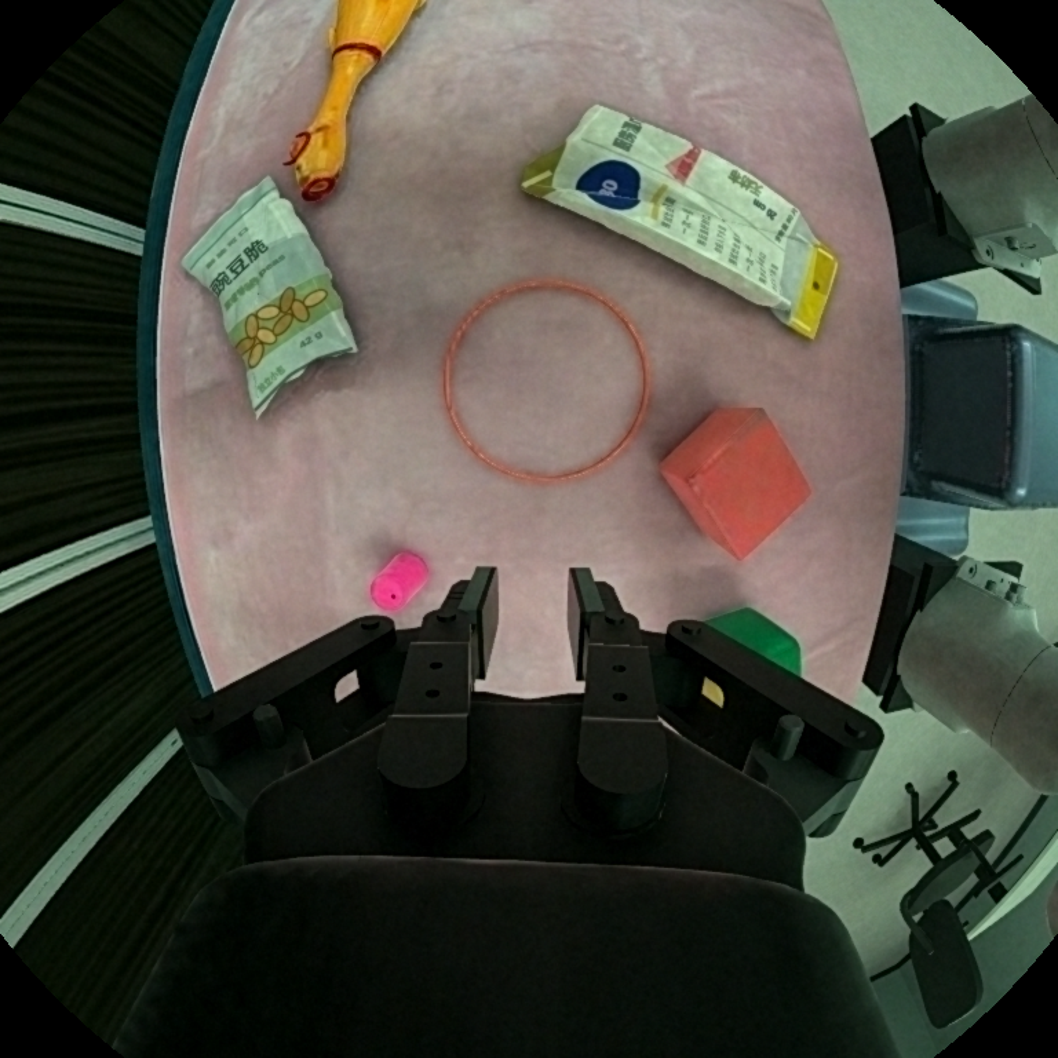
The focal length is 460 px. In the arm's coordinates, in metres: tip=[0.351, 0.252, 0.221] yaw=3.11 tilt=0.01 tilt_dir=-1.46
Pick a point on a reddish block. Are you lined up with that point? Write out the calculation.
Reddish block: pixel (730, 496)
Going straight down, the gripper lands at: (537, 497)
Error right in the image ≈ 0.116 m
Error up in the image ≈ 0.016 m
Image right, in the arm's axes = (cos(yaw), sin(yaw)) = (cos(3.11), sin(3.11)) = (-1.000, 0.032)
Image up, in the arm's axes = (-sin(yaw), cos(yaw)) = (-0.032, -1.000)
Move = error right × image right + error up × image up = 0.116 × (-1.000, 0.032) + 0.016 × (-0.032, -1.000) = (-0.117, -0.012) m
Target = tip + move = (0.351, 0.252) + (-0.117, -0.012) = (0.234, 0.240) m
Distance to move = √((-0.117)² + (-0.012)²) = 0.118 m
Lined up (within 0.02 m)? 0.118 ≥ 0.02, so no
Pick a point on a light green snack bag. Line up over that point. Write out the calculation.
Light green snack bag: pixel (276, 248)
Going straight down, the gripper lands at: (537, 497)
Error right in the image ≈ -0.194 m
Error up in the image ≈ 0.196 m
Image right, in the arm's axes = (cos(yaw), sin(yaw)) = (cos(3.11), sin(3.11)) = (-1.000, 0.032)
Image up, in the arm's axes = (-sin(yaw), cos(yaw)) = (-0.032, -1.000)
Move = error right × image right + error up × image up = -0.194 × (-1.000, 0.032) + 0.196 × (-0.032, -1.000) = (0.188, -0.202) m
Target = tip + move = (0.351, 0.252) + (0.188, -0.202) = (0.539, 0.050) m
Distance to move = √(0.188² + (-0.202)²) = 0.276 m
Lined up before moving (within 0.02 m)? 0.276 ≥ 0.02, so no
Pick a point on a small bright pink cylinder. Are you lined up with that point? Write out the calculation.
Small bright pink cylinder: pixel (400, 579)
Going straight down, the gripper lands at: (537, 497)
Error right in the image ≈ -0.093 m
Error up in the image ≈ -0.049 m
Image right, in the arm's axes = (cos(yaw), sin(yaw)) = (cos(3.11), sin(3.11)) = (-1.000, 0.032)
Image up, in the arm's axes = (-sin(yaw), cos(yaw)) = (-0.032, -1.000)
Move = error right × image right + error up × image up = -0.093 × (-1.000, 0.032) + (-0.049) × (-0.032, -1.000) = (0.095, 0.046) m
Target = tip + move = (0.351, 0.252) + (0.095, 0.046) = (0.446, 0.298) m
Distance to move = √(0.095² + 0.046²) = 0.106 m
Lined up (within 0.02 m)? 0.106 ≥ 0.02, so no
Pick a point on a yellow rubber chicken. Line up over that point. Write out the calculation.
Yellow rubber chicken: pixel (313, 174)
Going straight down, the gripper lands at: (537, 497)
Error right in the image ≈ -0.166 m
Error up in the image ≈ 0.254 m
Image right, in the arm's axes = (cos(yaw), sin(yaw)) = (cos(3.11), sin(3.11)) = (-1.000, 0.032)
Image up, in the arm's axes = (-sin(yaw), cos(yaw)) = (-0.032, -1.000)
Move = error right × image right + error up × image up = -0.166 × (-1.000, 0.032) + 0.254 × (-0.032, -1.000) = (0.158, -0.259) m
Target = tip + move = (0.351, 0.252) + (0.158, -0.259) = (0.509, -0.007) m
Distance to move = √(0.158² + (-0.259)²) = 0.303 m
Lined up before moving (within 0.02 m)? 0.303 ≥ 0.02, so no
